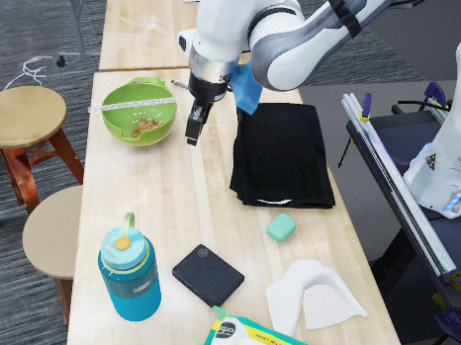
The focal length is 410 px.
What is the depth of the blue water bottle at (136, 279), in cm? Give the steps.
Physical size ~ 8.6 cm
Opposite edges: (107, 289), (158, 273)
Size in pixels = sqrt((158 - 107)**2 + (289 - 273)**2) = 53 px
Depth = focal length * physical size / size in pixels = 410 * 8.6 / 53 = 66.5 cm
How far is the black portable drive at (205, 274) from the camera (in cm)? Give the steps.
Physical size ~ 12.0 cm
Opposite edges: (185, 257), (231, 295)
Size in pixels = sqrt((231 - 185)**2 + (295 - 257)**2) = 60 px
Depth = focal length * physical size / size in pixels = 410 * 12.0 / 60 = 82.0 cm
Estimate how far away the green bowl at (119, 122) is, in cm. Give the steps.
Physical size ~ 16.1 cm
Opposite edges: (108, 129), (174, 122)
Size in pixels = sqrt((174 - 108)**2 + (129 - 122)**2) = 66 px
Depth = focal length * physical size / size in pixels = 410 * 16.1 / 66 = 100.0 cm
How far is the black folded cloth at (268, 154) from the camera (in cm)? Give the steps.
Physical size ~ 23.2 cm
Opposite edges: (232, 153), (326, 156)
Size in pixels = sqrt((326 - 232)**2 + (156 - 153)**2) = 94 px
Depth = focal length * physical size / size in pixels = 410 * 23.2 / 94 = 101.2 cm
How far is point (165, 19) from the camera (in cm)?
143.6
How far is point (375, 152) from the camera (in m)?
1.09
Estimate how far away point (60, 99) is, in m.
1.61
